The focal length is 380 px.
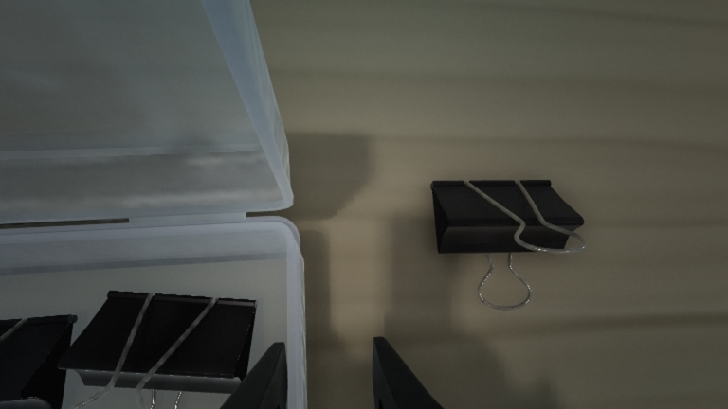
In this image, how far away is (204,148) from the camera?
106 millimetres

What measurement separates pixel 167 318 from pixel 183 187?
1.94 inches

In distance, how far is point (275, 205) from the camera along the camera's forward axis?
0.10 metres

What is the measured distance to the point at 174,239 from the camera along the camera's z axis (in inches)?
4.61

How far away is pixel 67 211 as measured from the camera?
9.8 cm

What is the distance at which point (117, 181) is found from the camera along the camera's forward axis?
0.10 m

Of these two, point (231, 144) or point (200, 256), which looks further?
point (200, 256)

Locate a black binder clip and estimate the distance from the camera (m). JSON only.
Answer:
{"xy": [128, 348], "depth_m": 0.109}

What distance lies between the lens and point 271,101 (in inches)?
2.89

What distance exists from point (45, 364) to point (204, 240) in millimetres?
66

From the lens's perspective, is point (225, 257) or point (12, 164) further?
point (225, 257)

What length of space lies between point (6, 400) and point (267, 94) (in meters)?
0.12

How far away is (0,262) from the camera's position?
5.09 inches

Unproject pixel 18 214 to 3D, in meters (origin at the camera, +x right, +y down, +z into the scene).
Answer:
(-0.089, 0.003, 0.097)

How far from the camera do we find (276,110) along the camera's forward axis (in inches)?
3.18

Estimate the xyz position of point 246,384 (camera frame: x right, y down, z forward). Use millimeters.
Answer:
(-24, 37, 77)

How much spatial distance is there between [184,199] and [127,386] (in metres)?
0.07
